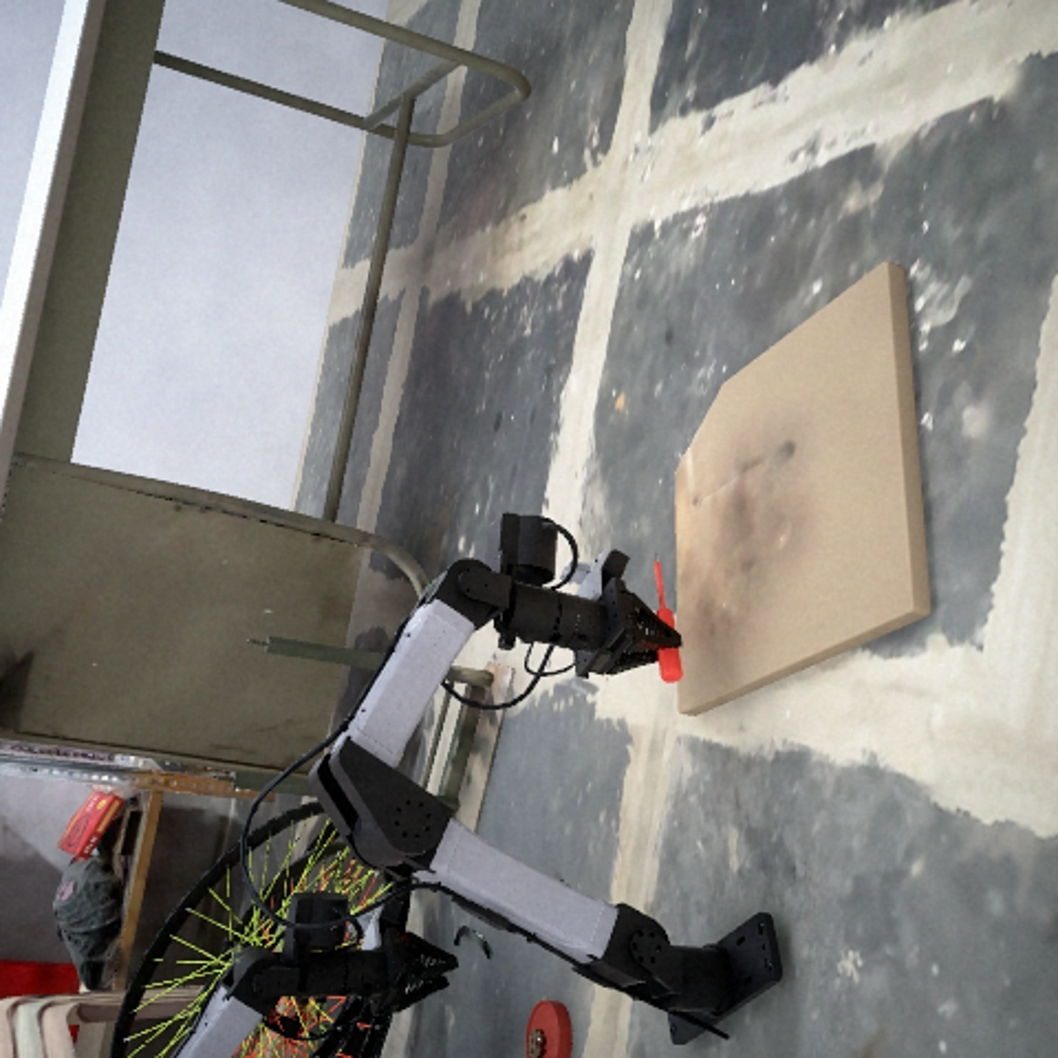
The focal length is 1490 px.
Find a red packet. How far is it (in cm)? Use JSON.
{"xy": [98, 823], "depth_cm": 300.0}
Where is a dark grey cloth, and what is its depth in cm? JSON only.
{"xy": [91, 909], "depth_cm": 295.5}
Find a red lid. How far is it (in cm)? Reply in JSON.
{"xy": [560, 1039], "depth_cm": 178.1}
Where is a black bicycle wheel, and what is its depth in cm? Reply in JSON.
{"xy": [173, 926], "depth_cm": 250.3}
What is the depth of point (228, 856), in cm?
253.4
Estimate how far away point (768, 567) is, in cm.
155.6
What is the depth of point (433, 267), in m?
2.861
